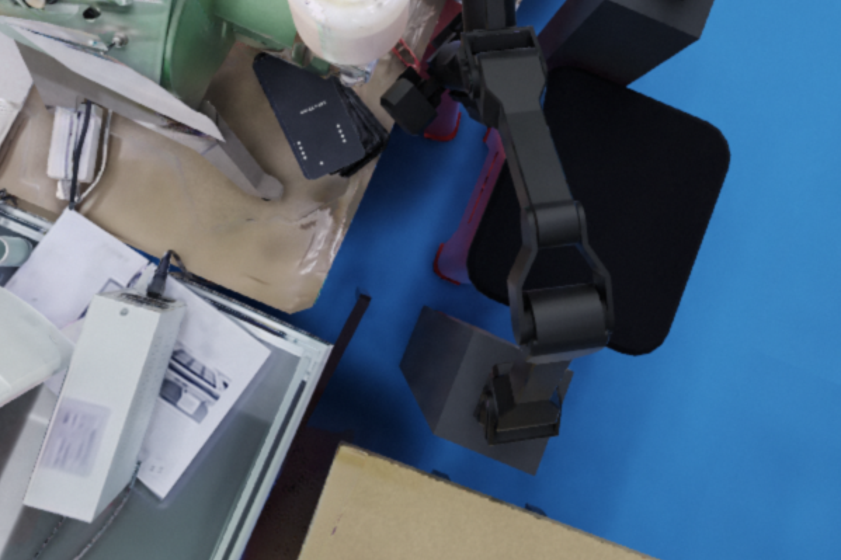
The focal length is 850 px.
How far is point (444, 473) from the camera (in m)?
1.81
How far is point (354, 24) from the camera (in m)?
0.62
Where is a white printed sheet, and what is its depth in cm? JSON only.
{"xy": [194, 378], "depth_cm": 103.7}
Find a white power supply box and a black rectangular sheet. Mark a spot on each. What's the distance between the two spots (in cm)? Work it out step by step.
White power supply box: pixel (110, 337), depth ≈ 88.1 cm
Black rectangular sheet: pixel (308, 129), depth ≈ 97.3 cm
Offset across the image ≈ 29.2 cm
Depth offset = 97.3 - 88.1 = 9.2 cm
Distance = √(offset across the image² + depth offset²) = √(29.2² + 9.2²) = 30.6 cm
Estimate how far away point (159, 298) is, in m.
0.99
